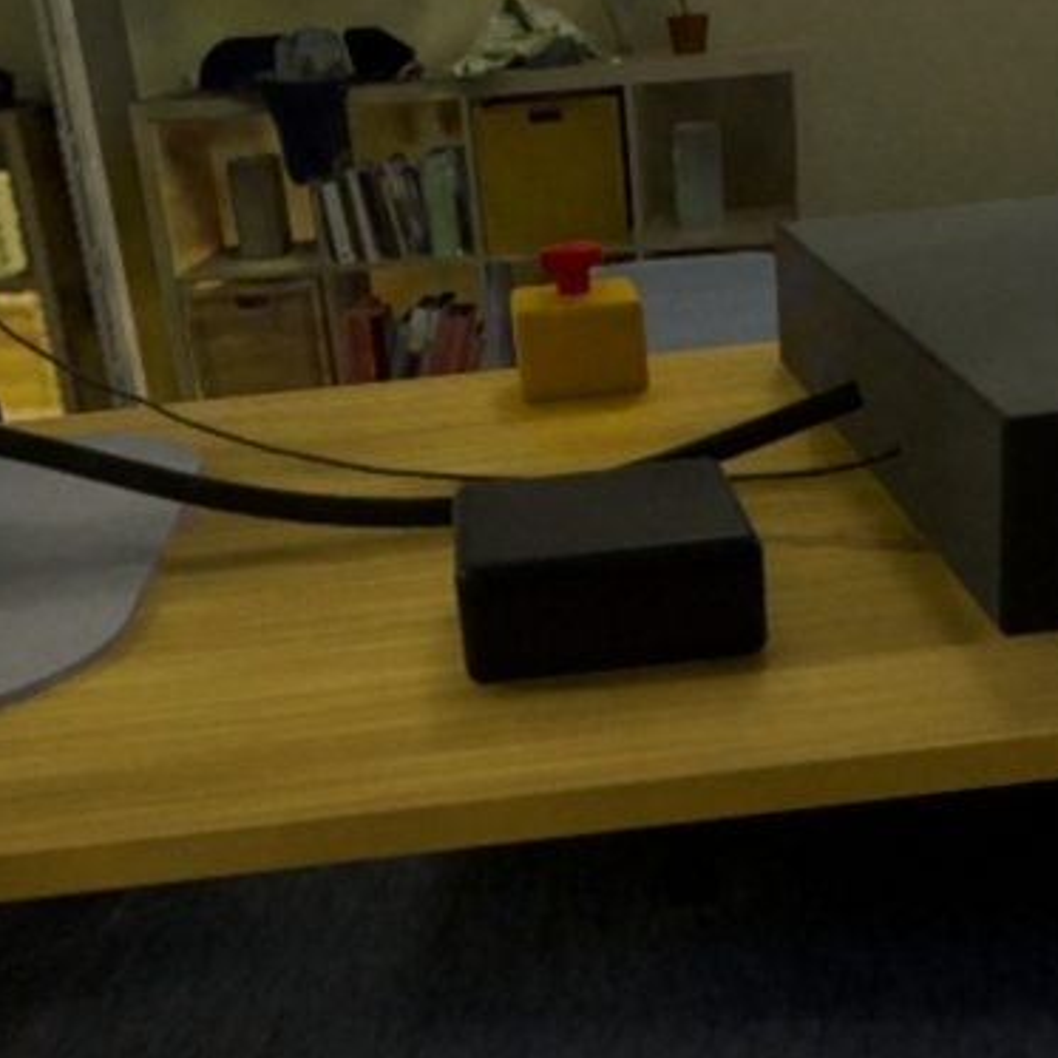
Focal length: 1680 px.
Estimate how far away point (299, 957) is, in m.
1.855
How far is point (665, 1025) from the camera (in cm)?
168.4
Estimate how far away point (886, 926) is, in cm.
181.4
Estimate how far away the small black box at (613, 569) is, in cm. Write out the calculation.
Physical size ~ 11.8 cm
Edge pixels: (454, 587), (762, 553)
Apparent size = sqrt((762 - 454)**2 + (587 - 553)**2) = 310 px
Depth = focal length * physical size / apparent size = 1680 * 11.8 / 310 = 63.9 cm
